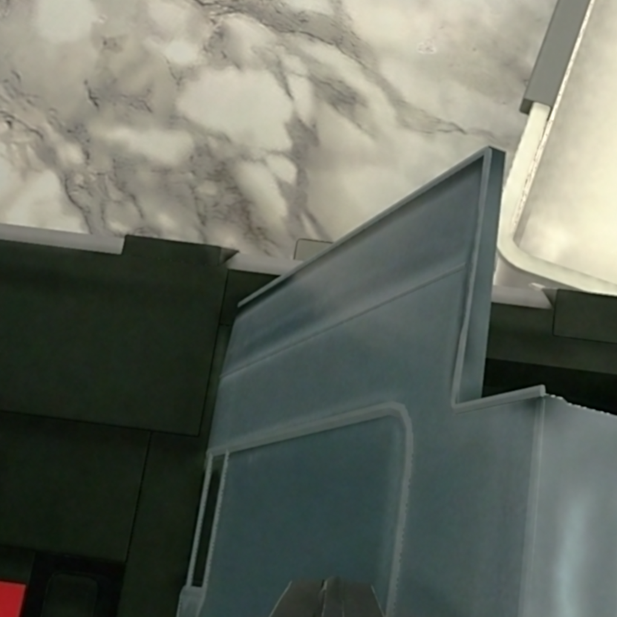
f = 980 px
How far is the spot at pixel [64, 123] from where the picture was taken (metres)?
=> 0.470 metres.
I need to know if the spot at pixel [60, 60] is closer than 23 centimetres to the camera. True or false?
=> False.
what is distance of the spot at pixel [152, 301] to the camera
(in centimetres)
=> 22.3 centimetres.
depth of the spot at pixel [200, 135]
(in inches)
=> 18.3 inches.
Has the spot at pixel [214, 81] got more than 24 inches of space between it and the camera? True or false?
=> False.
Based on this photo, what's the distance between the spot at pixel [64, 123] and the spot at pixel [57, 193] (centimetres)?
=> 3.5 centimetres.
